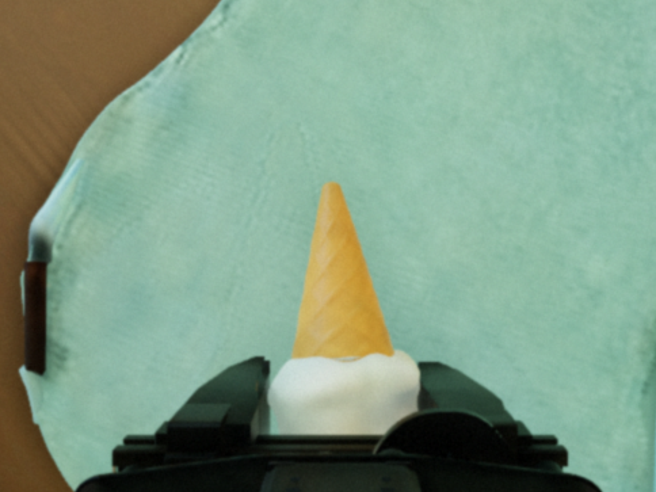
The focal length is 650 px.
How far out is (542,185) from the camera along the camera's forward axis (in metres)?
0.230

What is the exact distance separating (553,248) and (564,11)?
85 millimetres

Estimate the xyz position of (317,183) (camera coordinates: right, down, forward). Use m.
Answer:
(-0.003, -0.022, 0.231)

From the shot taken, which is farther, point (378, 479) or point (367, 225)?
point (367, 225)

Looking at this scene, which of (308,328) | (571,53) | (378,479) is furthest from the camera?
(571,53)

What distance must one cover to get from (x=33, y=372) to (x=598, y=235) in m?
0.206

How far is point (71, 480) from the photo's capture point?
0.238m

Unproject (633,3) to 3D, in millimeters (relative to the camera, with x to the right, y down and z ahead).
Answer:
(110, -87, 225)

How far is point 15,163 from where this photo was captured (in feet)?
0.773

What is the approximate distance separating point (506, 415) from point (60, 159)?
178 mm

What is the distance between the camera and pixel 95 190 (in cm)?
23.2

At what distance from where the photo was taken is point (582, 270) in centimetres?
23.1

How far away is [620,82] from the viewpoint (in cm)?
22.7

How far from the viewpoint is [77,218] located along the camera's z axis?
231 millimetres

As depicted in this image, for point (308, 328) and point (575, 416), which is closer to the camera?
point (308, 328)

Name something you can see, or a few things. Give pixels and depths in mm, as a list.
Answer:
- ice cream cone (346, 372): 161 mm

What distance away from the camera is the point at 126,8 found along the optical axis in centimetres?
23.2

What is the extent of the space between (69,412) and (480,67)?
192 mm
